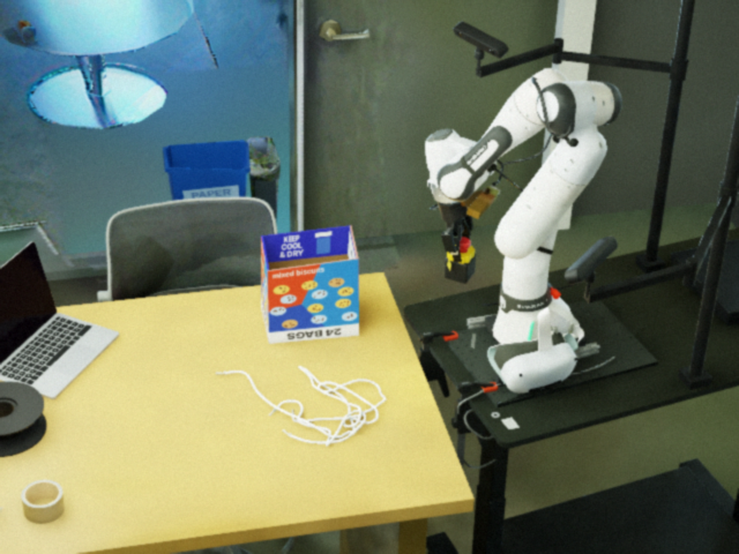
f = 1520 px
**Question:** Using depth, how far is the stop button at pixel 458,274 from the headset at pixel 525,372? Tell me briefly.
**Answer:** Around 0.43 meters.

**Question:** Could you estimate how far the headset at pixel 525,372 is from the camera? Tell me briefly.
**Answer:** 3.62 meters.

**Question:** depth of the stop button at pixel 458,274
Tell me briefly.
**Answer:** It's roughly 3.95 meters from the lens.

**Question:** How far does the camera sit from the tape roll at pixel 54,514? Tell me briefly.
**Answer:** That's 3.34 meters.

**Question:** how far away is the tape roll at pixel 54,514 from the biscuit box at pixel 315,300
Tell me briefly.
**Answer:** Somewhere around 0.89 meters.

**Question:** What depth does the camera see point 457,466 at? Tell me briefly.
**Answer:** Somewhere near 3.53 meters.

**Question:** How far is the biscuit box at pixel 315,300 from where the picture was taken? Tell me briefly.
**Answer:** Maybe 3.85 meters.

